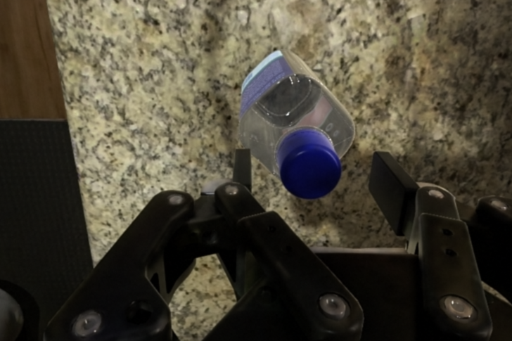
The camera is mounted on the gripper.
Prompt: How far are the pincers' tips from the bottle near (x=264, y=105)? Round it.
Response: Looks like 2 inches.

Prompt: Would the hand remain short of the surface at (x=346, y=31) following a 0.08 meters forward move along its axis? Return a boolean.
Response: True

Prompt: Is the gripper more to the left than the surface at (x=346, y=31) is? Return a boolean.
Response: True

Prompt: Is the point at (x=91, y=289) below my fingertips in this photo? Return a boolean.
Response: True.

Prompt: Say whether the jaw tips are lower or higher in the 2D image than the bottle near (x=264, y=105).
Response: The jaw tips are lower in the 2D image.

